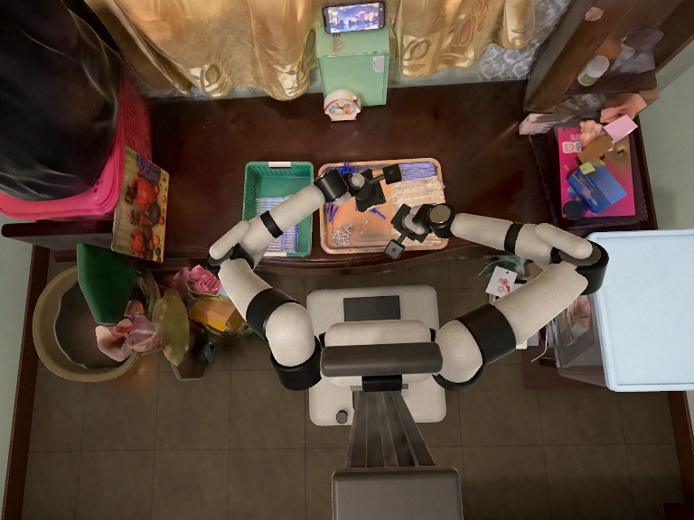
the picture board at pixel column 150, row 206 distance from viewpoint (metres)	1.2
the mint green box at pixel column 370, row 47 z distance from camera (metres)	1.1
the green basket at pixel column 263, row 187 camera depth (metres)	1.3
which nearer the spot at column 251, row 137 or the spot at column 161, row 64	spot at column 161, row 64
